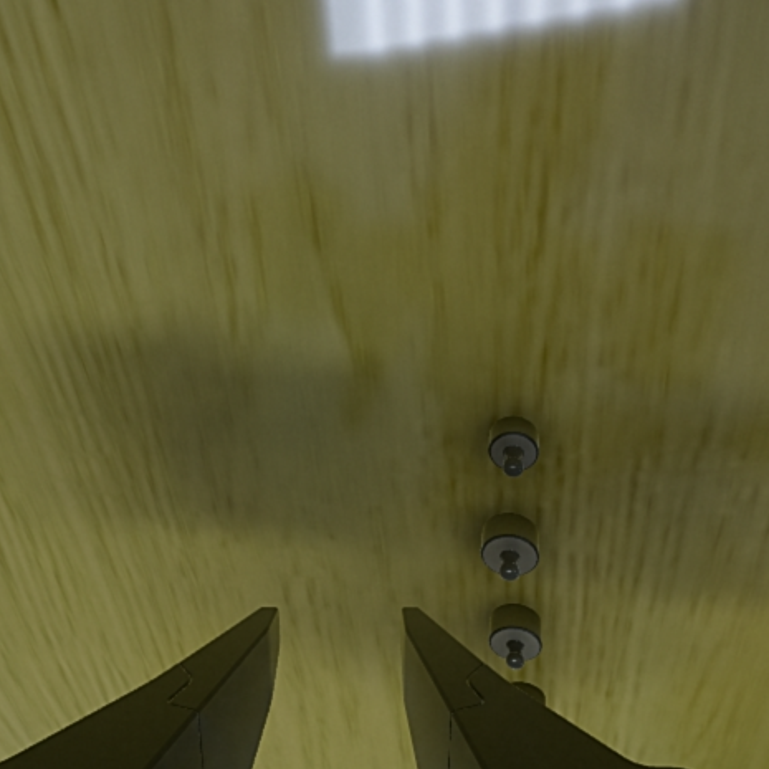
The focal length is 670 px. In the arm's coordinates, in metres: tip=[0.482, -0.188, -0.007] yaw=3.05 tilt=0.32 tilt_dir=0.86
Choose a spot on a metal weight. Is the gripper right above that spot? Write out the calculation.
Metal weight: at (498, 553)
Where the gripper would land: (370, 511)
Offset right in the picture ≈ 0.035 m
Offset up in the picture ≈ 0.001 m
Picture right, in the arm's axes = (cos(yaw), sin(yaw)) = (cos(3.05), sin(3.05)) = (-0.996, 0.091)
Picture up, in the arm's axes = (-sin(yaw), cos(yaw)) = (-0.091, -0.996)
Move = offset right · picture right + offset up · picture up = 0.035 · (-0.996, 0.091) + 0.001 · (-0.091, -0.996) = (-0.035, 0.002) m
Goal = tip + move = (0.482, -0.188) + (-0.035, 0.002) = (0.447, -0.186) m
Length of the move = √((-0.035)² + 0.002²) = 0.035 m
Lined up (within 0.02 m)? 0.035 ≥ 0.02, so no
